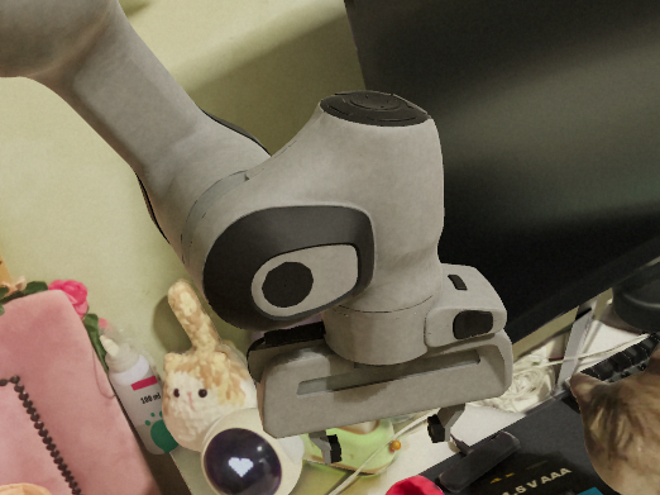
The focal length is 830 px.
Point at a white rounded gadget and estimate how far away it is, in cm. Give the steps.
Location: (243, 470)
Edge pixels: (207, 432), (293, 488)
Size in the image = √((293 − 207)² + (488 − 432)²) = 103 px
Real size ≈ 10.0 cm
Depth = focal length × real size / size in the image = 830 × 10.0 / 103 = 80.6 cm
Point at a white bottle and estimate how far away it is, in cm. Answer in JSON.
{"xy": [124, 375], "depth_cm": 86.4}
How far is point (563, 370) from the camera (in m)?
0.868
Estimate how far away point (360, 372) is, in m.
0.623
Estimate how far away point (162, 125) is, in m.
0.550
